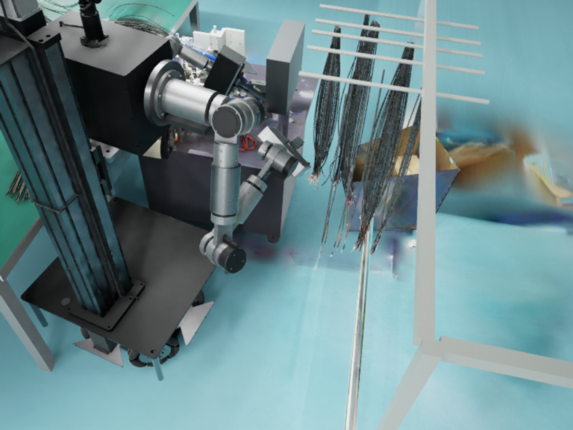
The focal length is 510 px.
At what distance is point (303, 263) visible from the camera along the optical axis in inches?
85.00

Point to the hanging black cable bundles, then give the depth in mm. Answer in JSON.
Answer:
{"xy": [393, 131], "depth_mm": 1389}

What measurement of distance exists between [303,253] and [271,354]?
1.615ft

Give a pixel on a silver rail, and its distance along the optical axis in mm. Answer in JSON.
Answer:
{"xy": [363, 295], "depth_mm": 1817}

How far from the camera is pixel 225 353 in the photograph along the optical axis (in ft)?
6.121

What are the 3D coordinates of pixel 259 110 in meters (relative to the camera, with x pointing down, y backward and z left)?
(-0.243, -1.173, 0.063)

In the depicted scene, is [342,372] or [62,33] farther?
[342,372]

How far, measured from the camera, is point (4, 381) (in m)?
1.750

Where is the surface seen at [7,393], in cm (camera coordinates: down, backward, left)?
(60.6, -172.5, 95.2)

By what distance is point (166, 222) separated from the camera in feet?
6.051

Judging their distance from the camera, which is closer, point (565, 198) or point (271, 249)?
point (271, 249)

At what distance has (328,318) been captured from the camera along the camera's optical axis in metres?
1.988

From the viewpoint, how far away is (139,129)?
1.204 meters

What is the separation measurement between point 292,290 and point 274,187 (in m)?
0.434

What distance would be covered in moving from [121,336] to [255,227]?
0.777m

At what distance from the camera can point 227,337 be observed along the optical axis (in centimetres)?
190.8

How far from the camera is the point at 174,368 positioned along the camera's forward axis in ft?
5.959

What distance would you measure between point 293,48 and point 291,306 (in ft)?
3.291

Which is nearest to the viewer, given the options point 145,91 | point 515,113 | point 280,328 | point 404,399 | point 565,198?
point 404,399
